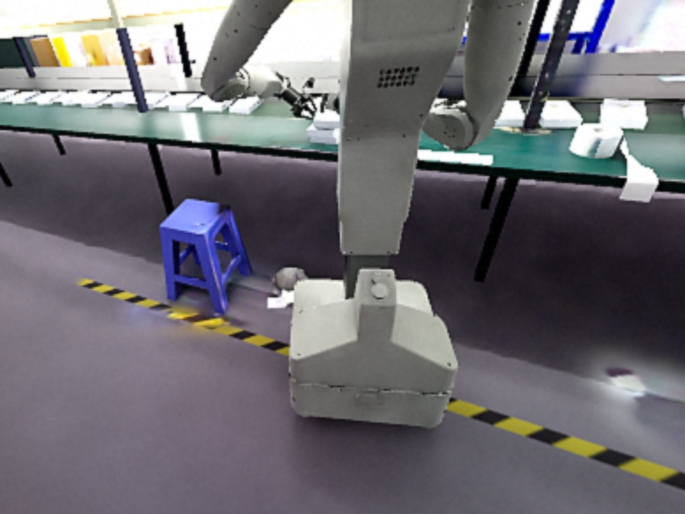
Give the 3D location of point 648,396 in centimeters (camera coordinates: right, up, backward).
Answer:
(94.8, -46.2, -171.7)

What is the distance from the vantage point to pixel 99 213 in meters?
2.42

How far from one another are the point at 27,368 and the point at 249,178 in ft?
6.24

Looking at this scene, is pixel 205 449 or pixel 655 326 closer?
pixel 205 449

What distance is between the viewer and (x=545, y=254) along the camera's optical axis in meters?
2.29

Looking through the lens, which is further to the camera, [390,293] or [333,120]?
[333,120]

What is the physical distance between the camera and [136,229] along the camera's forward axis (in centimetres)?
229.6

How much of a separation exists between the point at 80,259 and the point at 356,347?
1.85 meters

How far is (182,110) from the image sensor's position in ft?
6.36

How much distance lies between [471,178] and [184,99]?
187.7 cm

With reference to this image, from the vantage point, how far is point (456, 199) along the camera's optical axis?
8.727 feet

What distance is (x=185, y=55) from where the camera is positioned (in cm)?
234.4

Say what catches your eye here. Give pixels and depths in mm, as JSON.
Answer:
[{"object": "black post", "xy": [545, 78], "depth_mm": 1509}, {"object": "blue plastic stool", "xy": [205, 219], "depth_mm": 1658}, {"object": "white roll", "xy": [601, 139], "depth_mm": 1442}]

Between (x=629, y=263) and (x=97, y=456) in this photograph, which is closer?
(x=97, y=456)

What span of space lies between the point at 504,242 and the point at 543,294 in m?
0.38

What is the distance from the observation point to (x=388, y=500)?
131.9 cm

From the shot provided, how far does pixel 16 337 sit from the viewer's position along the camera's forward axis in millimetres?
1576

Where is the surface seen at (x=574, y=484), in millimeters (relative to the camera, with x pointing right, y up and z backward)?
(621, -667, -1447)
